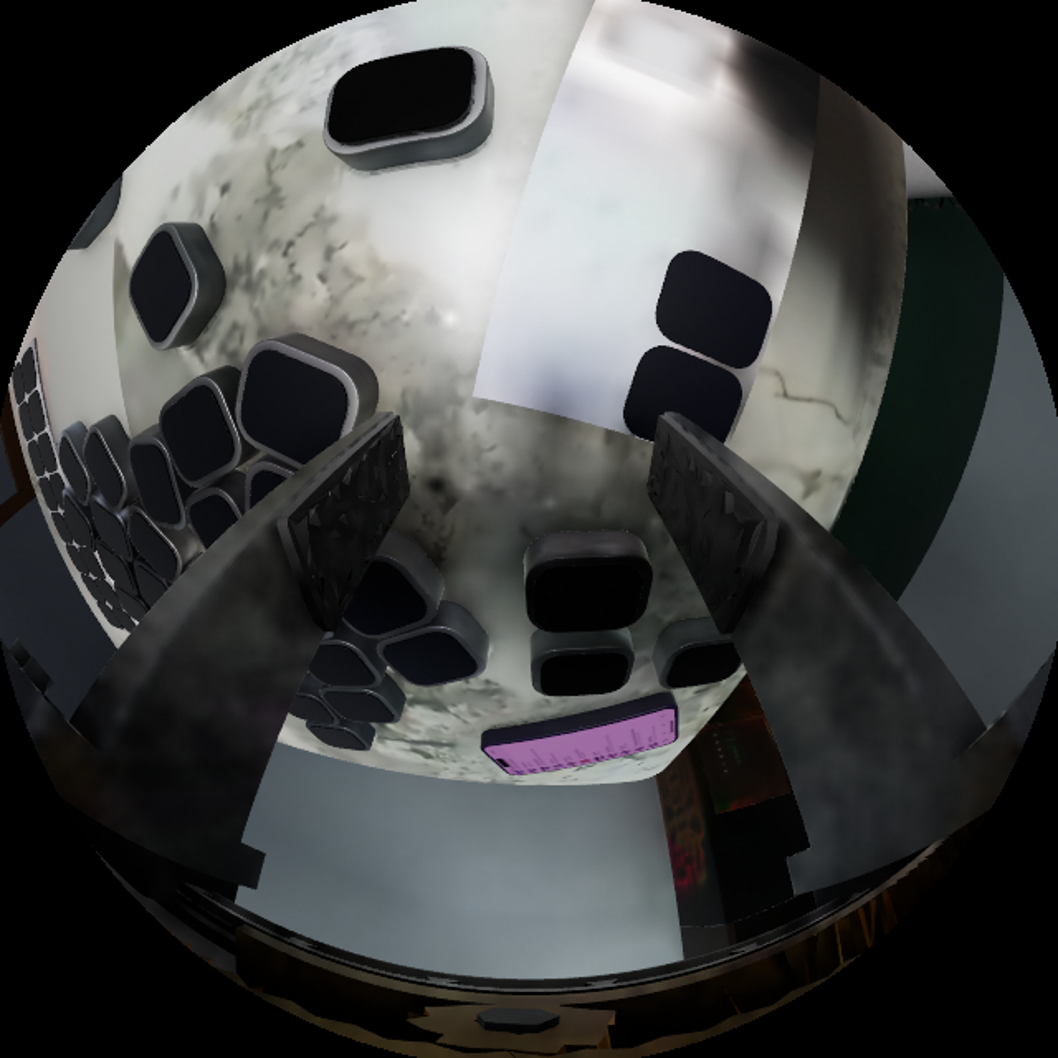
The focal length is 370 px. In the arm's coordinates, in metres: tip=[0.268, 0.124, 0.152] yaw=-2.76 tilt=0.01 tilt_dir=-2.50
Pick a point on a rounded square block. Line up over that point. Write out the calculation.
Rounded square block: pixel (452, 141)
Going straight down, the gripper lands at: (528, 400)
Error right in the picture: about -0.026 m
Error up in the picture: about 0.104 m
Picture right, in the arm's axes = (cos(yaw), sin(yaw)) = (cos(-2.76), sin(-2.76)) = (-0.928, -0.372)
Picture up, in the arm's axes = (-sin(yaw), cos(yaw)) = (0.372, -0.928)
Move = error right * picture right + error up * picture up = -0.026 * (-0.928, -0.372) + 0.104 * (0.372, -0.928) = (0.063, -0.087) m
Target = tip + move = (0.268, 0.124) + (0.063, -0.087) = (0.331, 0.037) m
Distance to move = sqrt(0.063^2 + (-0.087)^2) = 0.107 m
Lined up before the move (within 0.02 m)? 0.107 >= 0.02, so no
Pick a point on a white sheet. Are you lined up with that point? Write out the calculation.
White sheet: pixel (693, 142)
Going straight down, the gripper lands at: (528, 400)
Error right in the picture: about 0.066 m
Error up in the picture: about 0.120 m
Picture right, in the arm's axes = (cos(yaw), sin(yaw)) = (cos(-2.76), sin(-2.76)) = (-0.928, -0.372)
Picture up, in the arm's axes = (-sin(yaw), cos(yaw)) = (0.372, -0.928)
Move = error right * picture right + error up * picture up = 0.066 * (-0.928, -0.372) + 0.120 * (0.372, -0.928) = (-0.017, -0.136) m
Target = tip + move = (0.268, 0.124) + (-0.017, -0.136) = (0.251, -0.012) m
Distance to move = sqrt((-0.017)^2 + (-0.136)^2) = 0.137 m
Lined up (within 0.02 m)? 0.137 >= 0.02, so no
